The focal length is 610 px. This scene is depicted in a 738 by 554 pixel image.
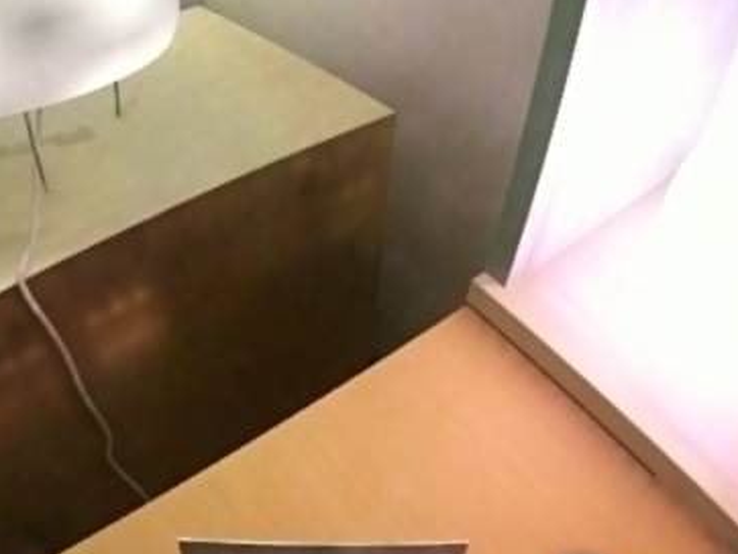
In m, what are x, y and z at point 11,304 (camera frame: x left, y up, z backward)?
(0.265, -0.018, -0.400)

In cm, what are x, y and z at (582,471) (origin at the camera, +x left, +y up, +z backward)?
(-11.0, -9.7, -28.8)

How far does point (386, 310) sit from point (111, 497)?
56.2 centimetres

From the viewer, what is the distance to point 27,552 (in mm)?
577

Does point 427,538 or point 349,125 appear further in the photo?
point 349,125

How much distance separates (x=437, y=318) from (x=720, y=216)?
69.6 cm

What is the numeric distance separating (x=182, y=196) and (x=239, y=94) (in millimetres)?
172

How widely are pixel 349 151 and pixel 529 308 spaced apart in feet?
0.947

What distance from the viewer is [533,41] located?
1.867 ft

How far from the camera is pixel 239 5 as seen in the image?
96.6cm

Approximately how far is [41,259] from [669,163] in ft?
1.579

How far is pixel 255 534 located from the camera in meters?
0.254

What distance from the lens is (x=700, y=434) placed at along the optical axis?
11.19 inches

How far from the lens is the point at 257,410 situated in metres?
0.731

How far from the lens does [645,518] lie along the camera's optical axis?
270 mm

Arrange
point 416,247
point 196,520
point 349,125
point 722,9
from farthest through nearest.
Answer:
point 416,247 → point 349,125 → point 722,9 → point 196,520

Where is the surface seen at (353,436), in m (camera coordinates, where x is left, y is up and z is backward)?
(0.007, -0.078, -0.294)

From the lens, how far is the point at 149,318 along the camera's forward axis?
514 millimetres

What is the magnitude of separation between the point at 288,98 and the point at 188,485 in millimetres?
423

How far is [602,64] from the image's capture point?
0.263 metres

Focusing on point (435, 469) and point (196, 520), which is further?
point (435, 469)

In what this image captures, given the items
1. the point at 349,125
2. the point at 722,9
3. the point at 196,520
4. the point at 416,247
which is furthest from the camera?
the point at 416,247

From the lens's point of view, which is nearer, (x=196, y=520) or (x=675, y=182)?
(x=196, y=520)
